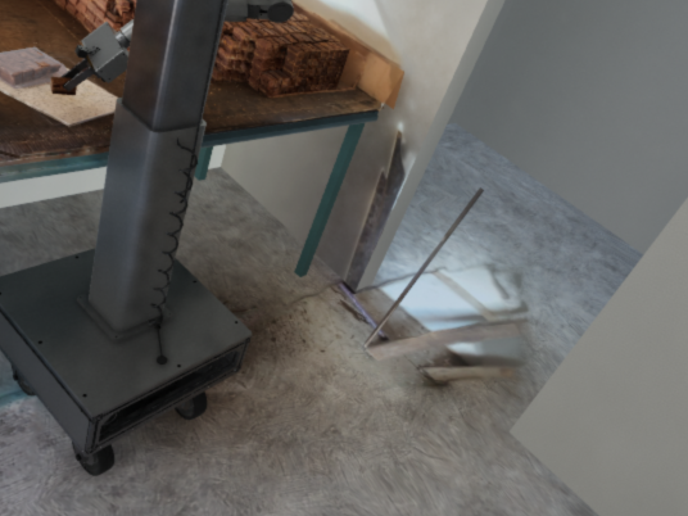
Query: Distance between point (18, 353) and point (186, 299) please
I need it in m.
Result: Taking depth into account, point (18, 353) and point (186, 299) are 0.46 m apart.
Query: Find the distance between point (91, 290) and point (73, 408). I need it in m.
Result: The straight-line distance between point (91, 290) and point (73, 408) is 0.33 m.
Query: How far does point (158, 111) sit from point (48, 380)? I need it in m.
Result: The 3D distance between point (48, 380) and point (158, 111) comes to 0.77 m.
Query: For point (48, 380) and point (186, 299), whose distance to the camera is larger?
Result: Comparing point (186, 299) and point (48, 380), the more distant object is point (186, 299).
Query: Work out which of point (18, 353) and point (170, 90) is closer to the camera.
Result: Point (18, 353) and point (170, 90) differ in depth, and the closer of them is point (170, 90).
